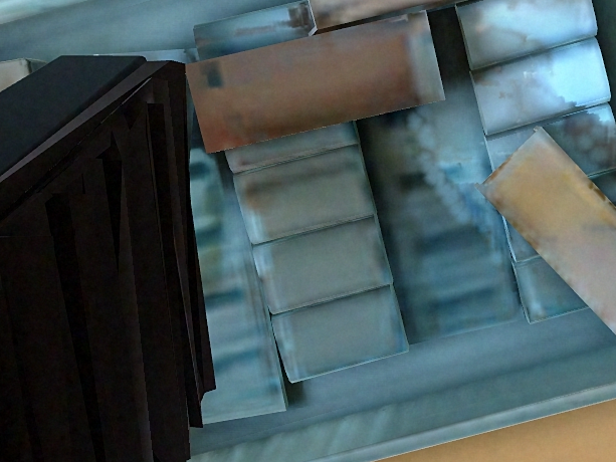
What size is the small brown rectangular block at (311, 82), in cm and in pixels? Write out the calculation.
Physical size ≈ 3.3 cm
Endpoints: (195, 109), (436, 54)
Size in pixels = sqrt((436 - 195)^2 + (109 - 54)^2) = 247 px
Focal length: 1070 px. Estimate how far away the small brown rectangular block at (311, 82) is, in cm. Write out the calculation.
Depth = focal length * physical size / size in pixels = 1070 * 3.3 / 247 = 14.3 cm
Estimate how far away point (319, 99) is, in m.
0.14
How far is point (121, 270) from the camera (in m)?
0.06
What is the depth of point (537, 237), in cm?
14.6
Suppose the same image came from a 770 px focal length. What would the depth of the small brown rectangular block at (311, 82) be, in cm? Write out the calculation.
Depth = focal length * physical size / size in pixels = 770 * 3.3 / 247 = 10.3 cm
